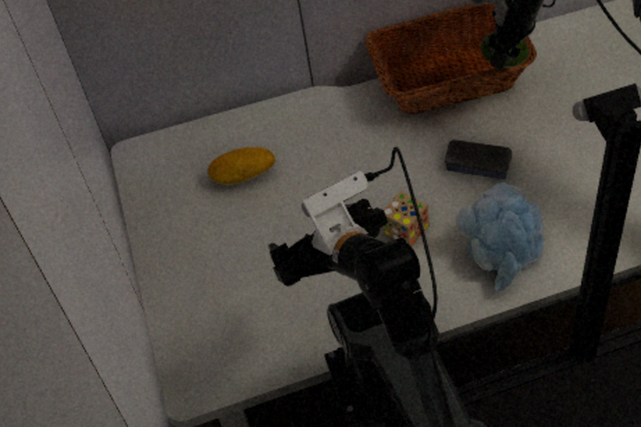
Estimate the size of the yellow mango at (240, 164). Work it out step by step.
Actual size ≈ 11.6 cm
Opposite edges: (208, 175), (273, 154)
Size in pixels = √((273 - 208)² + (175 - 154)²) = 68 px
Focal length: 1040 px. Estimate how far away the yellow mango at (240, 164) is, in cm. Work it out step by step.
Depth = focal length · actual size / size in pixels = 1040 · 11.6 / 68 = 177.4 cm
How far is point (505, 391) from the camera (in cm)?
152.0
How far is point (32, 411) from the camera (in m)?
0.75
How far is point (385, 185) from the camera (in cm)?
180.5
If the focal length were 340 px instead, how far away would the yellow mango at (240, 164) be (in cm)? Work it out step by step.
Depth = focal length · actual size / size in pixels = 340 · 11.6 / 68 = 58.0 cm
